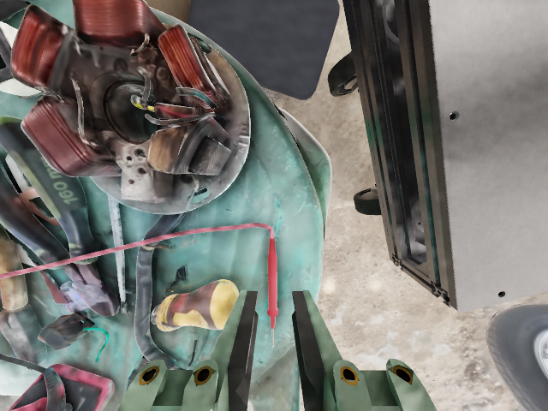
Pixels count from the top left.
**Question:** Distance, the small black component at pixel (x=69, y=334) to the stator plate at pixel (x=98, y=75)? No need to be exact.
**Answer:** 21 cm.

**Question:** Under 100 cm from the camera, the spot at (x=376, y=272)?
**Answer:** Yes.

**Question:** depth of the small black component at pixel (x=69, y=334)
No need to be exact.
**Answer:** 14 cm.

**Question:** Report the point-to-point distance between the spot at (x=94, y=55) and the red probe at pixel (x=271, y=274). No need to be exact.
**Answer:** 17 cm.

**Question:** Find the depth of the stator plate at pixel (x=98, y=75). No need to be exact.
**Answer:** 8 cm.

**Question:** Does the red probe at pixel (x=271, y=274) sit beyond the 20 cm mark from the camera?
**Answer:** No.

